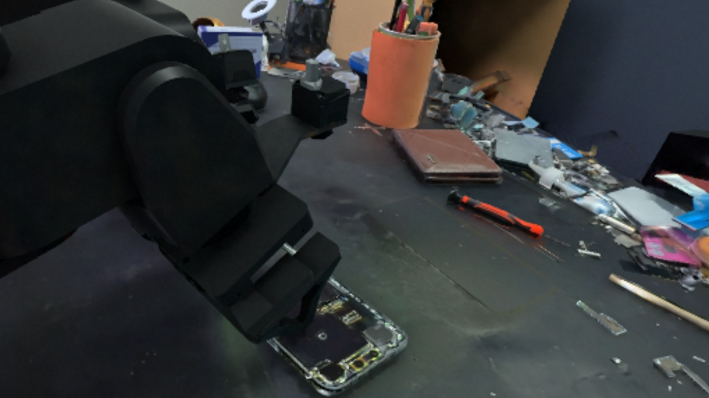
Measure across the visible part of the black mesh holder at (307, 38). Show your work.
Actual size ≈ 8.7 cm
Edges: (285, 29), (333, 35)
Size in pixels = √((333 - 285)² + (35 - 29)²) = 48 px
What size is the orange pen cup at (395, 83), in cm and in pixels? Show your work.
Actual size ≈ 12.2 cm
Edges: (387, 127), (406, 34)
Size in pixels = √((406 - 387)² + (127 - 34)²) = 95 px
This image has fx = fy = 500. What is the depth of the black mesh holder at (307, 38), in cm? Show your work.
Depth = focal length × actual size / size in pixels = 500 × 8.7 / 48 = 90.6 cm
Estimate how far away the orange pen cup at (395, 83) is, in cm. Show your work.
Depth = focal length × actual size / size in pixels = 500 × 12.2 / 95 = 64.2 cm
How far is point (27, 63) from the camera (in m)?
0.164
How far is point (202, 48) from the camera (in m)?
0.190
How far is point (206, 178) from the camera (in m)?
0.210
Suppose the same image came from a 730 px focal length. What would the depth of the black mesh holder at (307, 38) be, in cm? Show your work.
Depth = focal length × actual size / size in pixels = 730 × 8.7 / 48 = 132.3 cm
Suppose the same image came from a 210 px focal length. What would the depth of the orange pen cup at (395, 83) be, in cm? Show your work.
Depth = focal length × actual size / size in pixels = 210 × 12.2 / 95 = 27.0 cm
